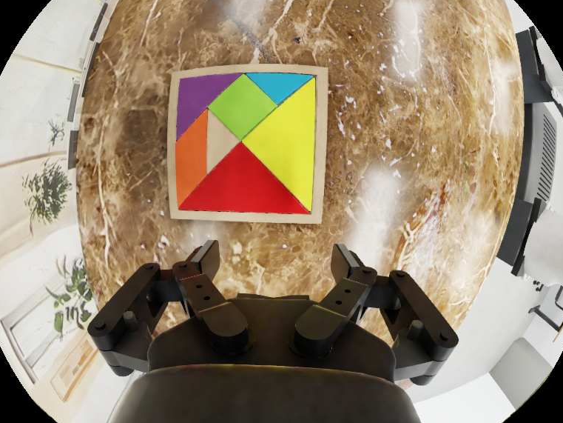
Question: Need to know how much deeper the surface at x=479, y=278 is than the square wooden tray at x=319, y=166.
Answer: Approx. 5.7 cm

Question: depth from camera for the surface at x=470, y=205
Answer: Approx. 22.2 cm

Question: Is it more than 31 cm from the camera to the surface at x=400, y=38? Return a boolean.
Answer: False

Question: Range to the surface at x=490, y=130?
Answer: Approx. 19.3 cm

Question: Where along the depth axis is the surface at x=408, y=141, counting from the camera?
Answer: Approx. 20.3 cm

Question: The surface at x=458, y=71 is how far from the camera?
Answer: Approx. 17.5 cm

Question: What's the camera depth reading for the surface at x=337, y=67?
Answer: Approx. 18.4 cm

